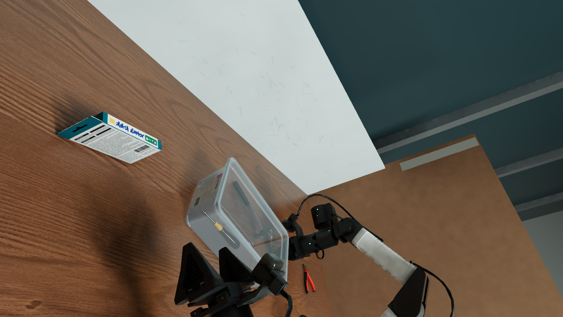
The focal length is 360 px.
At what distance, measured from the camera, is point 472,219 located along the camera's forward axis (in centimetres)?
137.1

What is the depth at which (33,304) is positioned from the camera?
0.46 metres

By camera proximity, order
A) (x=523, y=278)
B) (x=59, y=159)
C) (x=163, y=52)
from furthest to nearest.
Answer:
(x=523, y=278) → (x=163, y=52) → (x=59, y=159)

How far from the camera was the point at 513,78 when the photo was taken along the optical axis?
1.55 metres

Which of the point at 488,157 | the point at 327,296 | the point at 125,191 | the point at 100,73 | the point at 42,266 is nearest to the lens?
the point at 42,266

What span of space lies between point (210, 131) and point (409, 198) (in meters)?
0.91

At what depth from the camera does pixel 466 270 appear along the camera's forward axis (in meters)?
1.31

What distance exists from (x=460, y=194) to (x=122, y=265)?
4.206 feet

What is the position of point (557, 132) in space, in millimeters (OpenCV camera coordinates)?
(1623, -154, 2107)

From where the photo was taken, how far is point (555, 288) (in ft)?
3.86

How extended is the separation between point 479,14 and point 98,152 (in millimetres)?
1224

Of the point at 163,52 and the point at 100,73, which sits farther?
the point at 163,52

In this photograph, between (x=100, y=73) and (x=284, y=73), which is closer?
(x=100, y=73)

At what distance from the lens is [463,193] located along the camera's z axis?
1.42 m

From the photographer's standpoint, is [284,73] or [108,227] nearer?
[108,227]

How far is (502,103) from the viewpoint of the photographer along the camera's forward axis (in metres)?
1.62

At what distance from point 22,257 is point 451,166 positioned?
1.46m

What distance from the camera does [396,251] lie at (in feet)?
4.74

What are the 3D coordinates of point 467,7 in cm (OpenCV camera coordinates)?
(60.2, -48.8, 115.8)

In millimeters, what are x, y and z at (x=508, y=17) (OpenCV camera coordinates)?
(777, -483, 1228)

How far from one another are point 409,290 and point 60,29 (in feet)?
3.05

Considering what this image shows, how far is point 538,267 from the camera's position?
1.22 metres

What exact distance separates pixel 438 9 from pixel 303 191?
0.93 m
